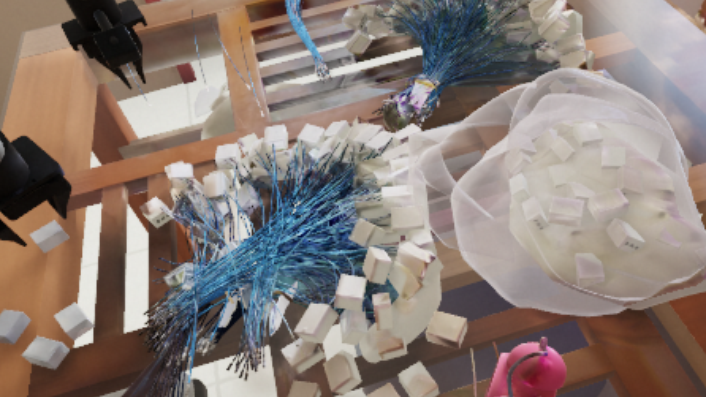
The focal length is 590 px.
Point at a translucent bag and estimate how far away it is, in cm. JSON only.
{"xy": [599, 152], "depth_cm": 53.7}
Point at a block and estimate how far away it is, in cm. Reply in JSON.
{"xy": [11, 329], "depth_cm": 63.4}
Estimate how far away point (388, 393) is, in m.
0.55
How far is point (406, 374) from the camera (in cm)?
55.8
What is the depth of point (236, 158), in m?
0.74
